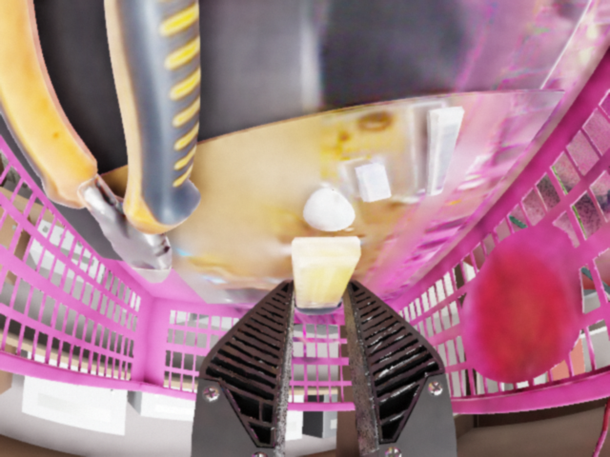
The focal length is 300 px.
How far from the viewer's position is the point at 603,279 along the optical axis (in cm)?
19.5

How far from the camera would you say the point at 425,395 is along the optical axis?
0.244 feet

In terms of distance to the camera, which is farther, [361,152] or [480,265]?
[480,265]

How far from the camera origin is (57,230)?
31.30 inches

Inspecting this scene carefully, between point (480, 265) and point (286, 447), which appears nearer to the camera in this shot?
point (480, 265)

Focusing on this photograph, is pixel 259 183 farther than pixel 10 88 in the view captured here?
Yes

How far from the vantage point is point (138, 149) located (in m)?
0.061

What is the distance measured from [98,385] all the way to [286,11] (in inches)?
10.08

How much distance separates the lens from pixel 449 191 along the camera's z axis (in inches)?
3.85

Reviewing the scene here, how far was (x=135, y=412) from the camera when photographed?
979 mm

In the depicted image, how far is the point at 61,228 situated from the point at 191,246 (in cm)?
105.0

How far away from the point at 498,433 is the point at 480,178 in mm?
895

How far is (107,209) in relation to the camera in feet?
0.307

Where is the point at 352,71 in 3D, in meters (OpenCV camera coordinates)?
(0.012, -0.038, 0.065)

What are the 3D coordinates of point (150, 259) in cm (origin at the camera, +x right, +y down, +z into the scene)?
(-7.2, 1.4, 12.4)

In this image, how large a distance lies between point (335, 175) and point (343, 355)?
463 mm

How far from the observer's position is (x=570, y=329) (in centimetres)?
8.6

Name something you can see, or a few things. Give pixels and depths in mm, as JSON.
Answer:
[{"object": "yellow lighter", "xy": [314, 274], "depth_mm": 92}, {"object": "pink plastic basket", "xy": [525, 296], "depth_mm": 118}]
